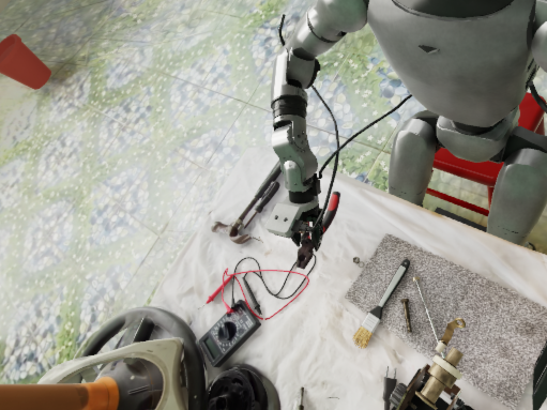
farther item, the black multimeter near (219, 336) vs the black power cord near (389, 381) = black multimeter
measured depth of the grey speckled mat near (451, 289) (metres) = 0.652
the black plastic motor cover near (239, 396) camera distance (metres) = 0.723
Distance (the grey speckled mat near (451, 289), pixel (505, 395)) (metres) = 0.178
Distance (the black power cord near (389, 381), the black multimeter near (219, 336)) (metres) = 0.361
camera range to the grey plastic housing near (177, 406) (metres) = 0.743
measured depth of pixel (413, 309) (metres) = 0.667
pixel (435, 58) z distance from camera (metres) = 0.456
